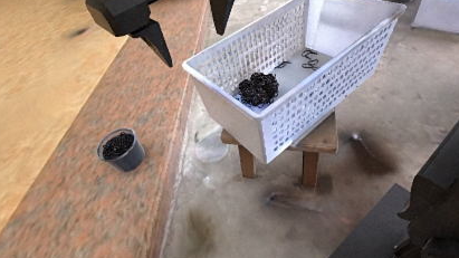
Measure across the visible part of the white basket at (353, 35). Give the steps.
Actual span ≈ 18.5 cm
Edge pixels: (267, 13), (341, 100)
Span in the image = √((341 - 267)² + (100 - 13)²) = 114 px
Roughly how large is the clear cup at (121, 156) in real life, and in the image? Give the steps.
Actual span ≈ 9.0 cm
Edge pixels: (110, 133), (129, 171)
Span in the image = √((129 - 110)² + (171 - 133)²) = 42 px
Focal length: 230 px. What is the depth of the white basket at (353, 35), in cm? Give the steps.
Depth = focal length · actual span / span in the image = 230 · 18.5 / 114 = 37.3 cm
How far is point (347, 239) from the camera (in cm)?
24.3
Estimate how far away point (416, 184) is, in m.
0.121
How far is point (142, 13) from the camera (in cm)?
20.9
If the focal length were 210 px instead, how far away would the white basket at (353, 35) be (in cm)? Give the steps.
Depth = focal length · actual span / span in the image = 210 · 18.5 / 114 = 34.1 cm
